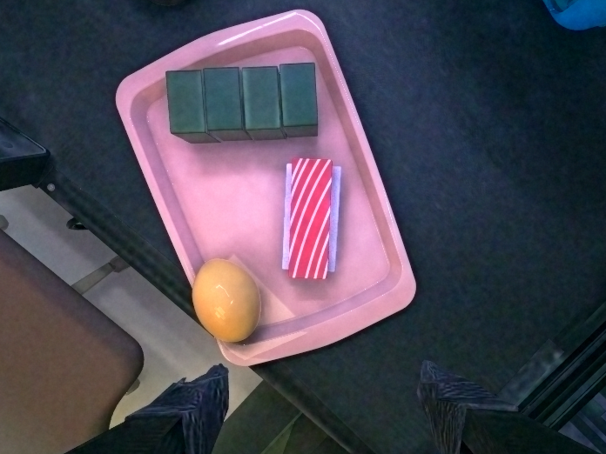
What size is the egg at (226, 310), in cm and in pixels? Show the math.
Real size ≈ 5.3 cm
Opposite edges: (226, 260), (226, 341)
Size in the image = 341 - 260 = 81 px
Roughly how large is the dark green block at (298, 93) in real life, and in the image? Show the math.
Real size ≈ 4.7 cm
Opposite edges: (297, 63), (301, 137)
Size in the image = sqrt((301 - 297)^2 + (137 - 63)^2) = 74 px
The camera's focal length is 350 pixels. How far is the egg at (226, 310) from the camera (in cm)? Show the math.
Distance = focal length * real size / size in the image = 350 * 5.3 / 81 = 22.9 cm
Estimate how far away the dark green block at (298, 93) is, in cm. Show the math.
Distance = focal length * real size / size in the image = 350 * 4.7 / 74 = 22.2 cm
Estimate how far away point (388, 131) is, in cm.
25.0
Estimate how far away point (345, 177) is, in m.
0.251
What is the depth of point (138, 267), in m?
0.259
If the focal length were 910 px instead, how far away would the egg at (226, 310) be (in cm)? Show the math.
Distance = focal length * real size / size in the image = 910 * 5.3 / 81 = 59.5 cm
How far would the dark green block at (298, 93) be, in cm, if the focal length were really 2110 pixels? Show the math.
Distance = focal length * real size / size in the image = 2110 * 4.7 / 74 = 134.0 cm
